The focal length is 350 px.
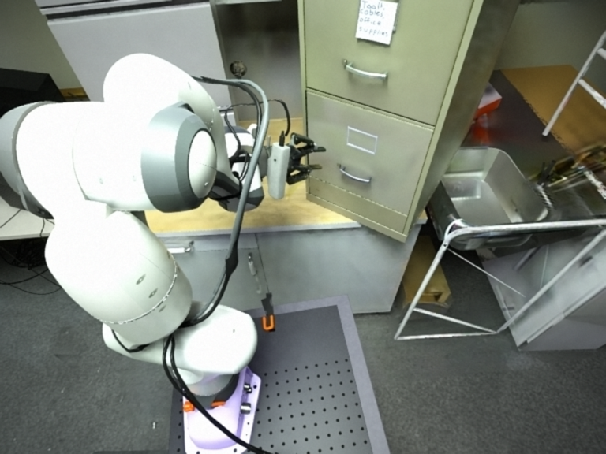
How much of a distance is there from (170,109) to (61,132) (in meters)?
0.098

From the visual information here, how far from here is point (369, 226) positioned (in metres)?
1.173

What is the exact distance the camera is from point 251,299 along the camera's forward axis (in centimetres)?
165.5

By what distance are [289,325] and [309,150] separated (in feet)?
1.533

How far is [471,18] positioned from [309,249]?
0.906m

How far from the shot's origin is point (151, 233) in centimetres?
38.5

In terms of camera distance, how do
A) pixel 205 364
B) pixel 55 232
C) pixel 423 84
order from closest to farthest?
pixel 55 232 → pixel 205 364 → pixel 423 84

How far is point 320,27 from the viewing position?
2.575 feet

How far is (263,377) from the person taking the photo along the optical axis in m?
0.849

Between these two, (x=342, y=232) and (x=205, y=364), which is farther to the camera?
(x=342, y=232)

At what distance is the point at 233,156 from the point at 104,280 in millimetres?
377

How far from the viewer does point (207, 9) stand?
84.7 cm

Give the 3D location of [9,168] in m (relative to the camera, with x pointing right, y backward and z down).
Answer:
(-0.282, -0.332, -0.056)

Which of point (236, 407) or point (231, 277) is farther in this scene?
point (231, 277)

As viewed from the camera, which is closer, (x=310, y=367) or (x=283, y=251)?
(x=310, y=367)

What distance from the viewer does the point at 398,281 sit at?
5.162 feet

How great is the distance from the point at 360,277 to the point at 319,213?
0.457 m

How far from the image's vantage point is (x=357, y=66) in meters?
0.801

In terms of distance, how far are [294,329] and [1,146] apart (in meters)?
0.738

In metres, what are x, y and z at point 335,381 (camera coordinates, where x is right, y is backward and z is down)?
(0.079, -0.837, 0.375)

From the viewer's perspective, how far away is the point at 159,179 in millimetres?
316

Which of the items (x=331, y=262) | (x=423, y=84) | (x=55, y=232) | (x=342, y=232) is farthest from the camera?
(x=331, y=262)

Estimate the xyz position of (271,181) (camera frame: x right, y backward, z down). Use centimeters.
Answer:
(-7.4, -82.5, -10.8)
